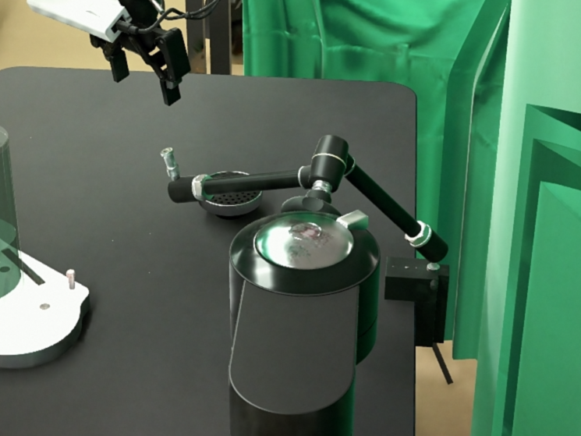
**Question:** Distance, the black jointed rod at pixel (329, 159) to the black coffee machine at pixel (281, 345)? (Unit: metres) Answer in JSON.
**Answer:** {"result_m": 0.42}

**Question:** What's the camera's distance to the black jointed rod at pixel (329, 159)? (Unit: metres) Answer in JSON.
**Answer:** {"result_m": 1.49}

**Question:** Depth check: is pixel (122, 434) in front of the round perforated dish at pixel (235, 212) from the camera's point of view? Answer in JSON.
**Answer:** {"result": true}

